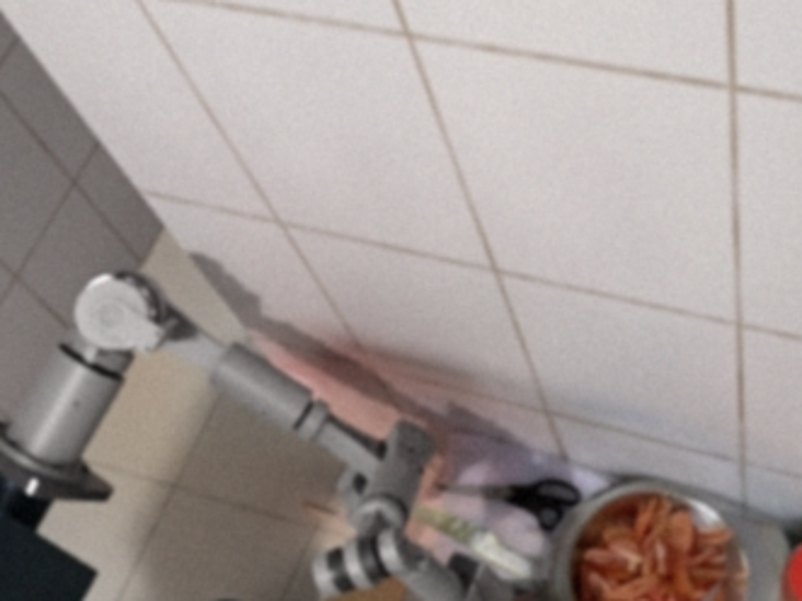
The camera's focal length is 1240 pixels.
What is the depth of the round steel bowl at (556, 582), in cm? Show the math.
Actual size ≈ 26.4 cm
Opposite edges: (542, 580), (748, 580)
Apparent size = 748 - 542 = 206 px
Depth = focal length × actual size / apparent size = 1240 × 26.4 / 206 = 158.9 cm
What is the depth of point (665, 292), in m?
1.175
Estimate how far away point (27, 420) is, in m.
1.344
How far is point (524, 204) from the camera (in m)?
1.118
